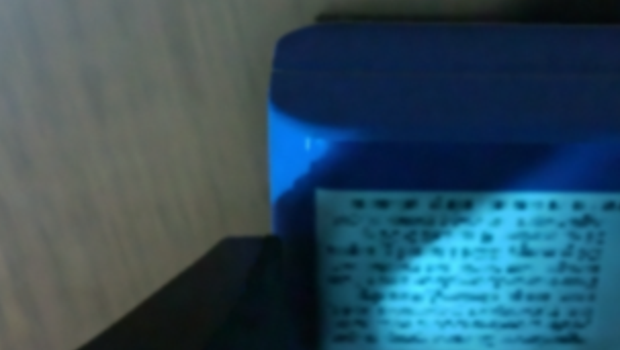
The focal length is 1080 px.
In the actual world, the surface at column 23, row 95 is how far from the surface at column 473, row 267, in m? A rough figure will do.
Close to 0.04 m.
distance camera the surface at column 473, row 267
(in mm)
The depth is 80 mm.
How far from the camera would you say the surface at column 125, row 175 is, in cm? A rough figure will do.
10 cm from the camera.
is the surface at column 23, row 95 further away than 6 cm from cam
yes
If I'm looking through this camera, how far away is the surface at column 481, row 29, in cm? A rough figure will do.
9 cm or so.
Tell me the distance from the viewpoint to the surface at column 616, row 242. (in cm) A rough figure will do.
8 cm, roughly.
